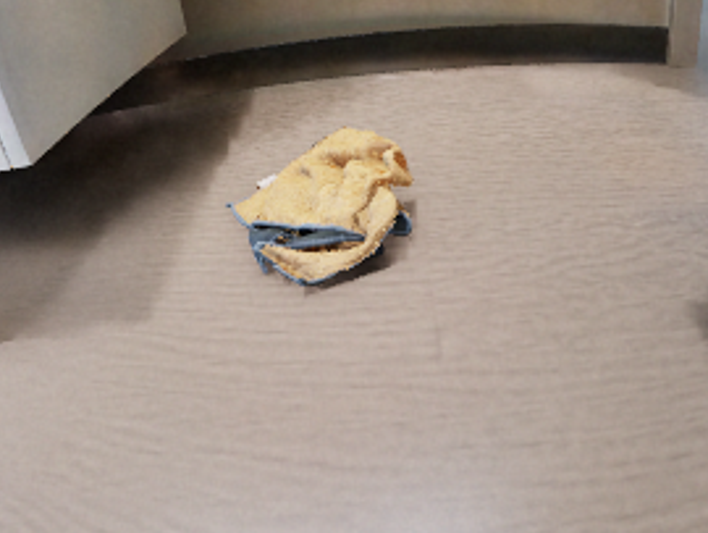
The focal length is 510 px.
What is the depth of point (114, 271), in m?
0.380
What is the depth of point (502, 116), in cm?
49.4
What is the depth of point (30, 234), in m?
0.456
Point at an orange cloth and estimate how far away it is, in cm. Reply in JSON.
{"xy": [336, 206], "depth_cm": 33.1}
